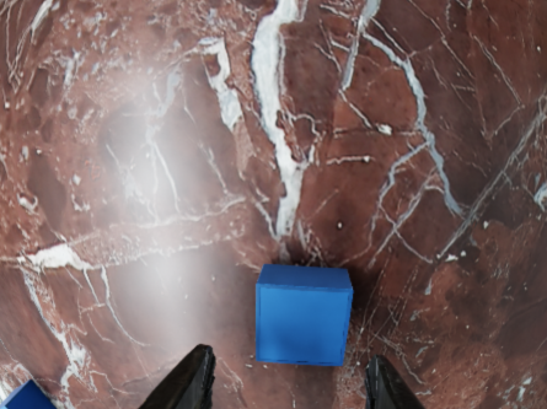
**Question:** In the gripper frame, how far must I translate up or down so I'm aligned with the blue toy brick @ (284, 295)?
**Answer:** 17 millimeters up

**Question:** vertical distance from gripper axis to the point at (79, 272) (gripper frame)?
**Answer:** 5 millimeters up

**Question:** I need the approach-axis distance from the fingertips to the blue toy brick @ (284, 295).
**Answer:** 18 millimeters

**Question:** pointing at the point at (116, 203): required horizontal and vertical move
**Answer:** 76 millimeters to the left; 37 millimeters up

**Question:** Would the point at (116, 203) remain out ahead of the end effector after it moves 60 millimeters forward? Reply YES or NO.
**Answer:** NO

